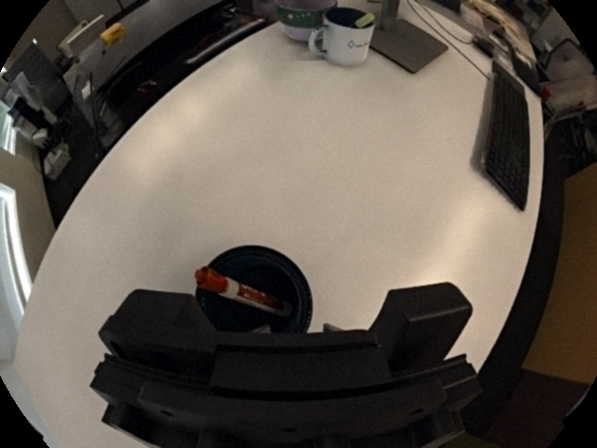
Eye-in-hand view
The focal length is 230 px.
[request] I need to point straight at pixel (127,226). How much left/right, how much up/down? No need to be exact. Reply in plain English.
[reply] Needs 0.26 m left and 0.00 m up to point at pixel (127,226).
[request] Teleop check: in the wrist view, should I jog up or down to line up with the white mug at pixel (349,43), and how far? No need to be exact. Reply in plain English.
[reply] I'd say 0.29 m up.
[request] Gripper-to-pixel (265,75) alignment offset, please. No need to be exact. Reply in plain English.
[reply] Jog 0.05 m left and 0.23 m up.
